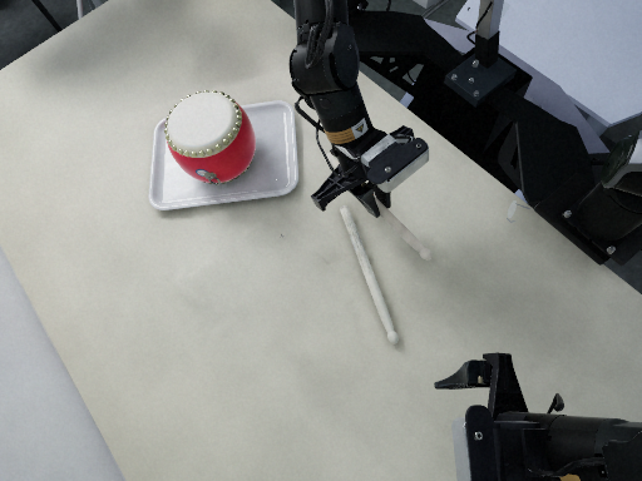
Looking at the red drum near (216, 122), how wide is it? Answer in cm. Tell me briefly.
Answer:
Best guess: 13.4 centimeters.
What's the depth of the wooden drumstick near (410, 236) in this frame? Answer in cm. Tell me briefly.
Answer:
Roughly 59.8 centimeters from the viewpoint.
